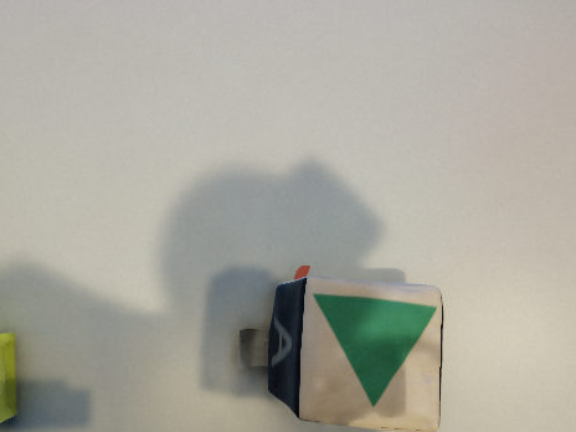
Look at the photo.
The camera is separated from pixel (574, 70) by 39.5 cm.
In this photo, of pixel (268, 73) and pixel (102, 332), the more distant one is pixel (268, 73).
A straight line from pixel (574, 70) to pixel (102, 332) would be 39.6 cm long.
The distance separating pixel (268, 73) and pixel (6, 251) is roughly 22.1 cm.
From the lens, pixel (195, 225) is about 33.5 cm away.
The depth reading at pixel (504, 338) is 34.9 cm.
